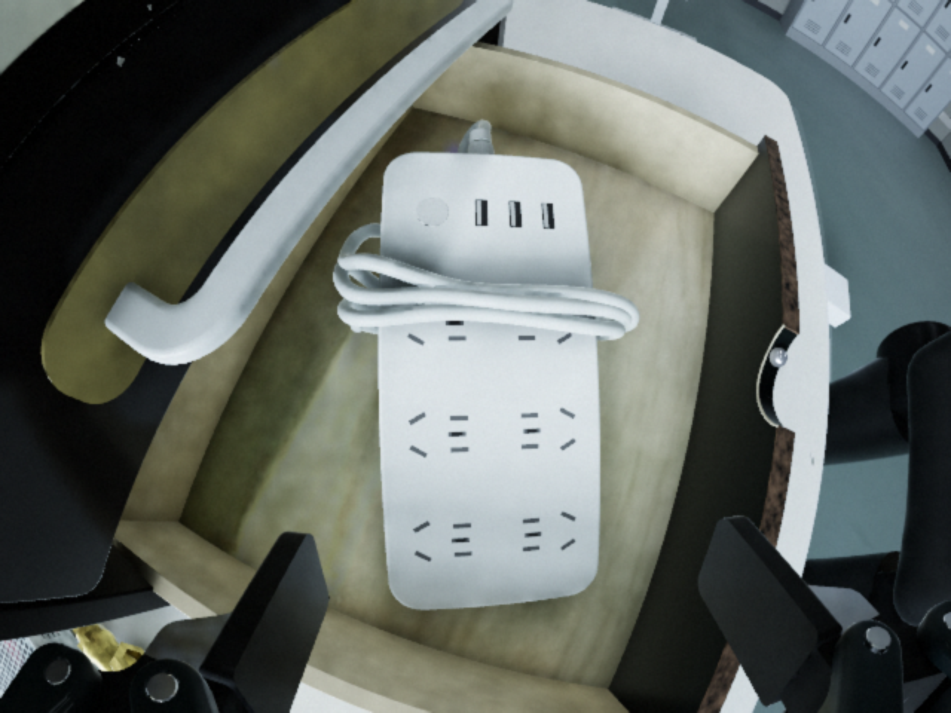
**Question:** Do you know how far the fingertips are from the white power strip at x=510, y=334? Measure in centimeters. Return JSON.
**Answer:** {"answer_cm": 8.3}

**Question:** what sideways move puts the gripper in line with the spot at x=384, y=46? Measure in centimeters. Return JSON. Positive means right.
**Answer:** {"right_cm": -4.1}

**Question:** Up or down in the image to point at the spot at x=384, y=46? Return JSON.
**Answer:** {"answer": "up"}

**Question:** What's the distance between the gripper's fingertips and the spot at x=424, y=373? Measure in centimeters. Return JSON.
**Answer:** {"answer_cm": 7.6}

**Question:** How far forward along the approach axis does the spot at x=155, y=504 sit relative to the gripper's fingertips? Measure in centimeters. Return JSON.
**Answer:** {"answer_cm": 5.1}

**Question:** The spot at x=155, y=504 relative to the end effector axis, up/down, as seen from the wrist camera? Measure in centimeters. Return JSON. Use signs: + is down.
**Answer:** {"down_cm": 4.2}

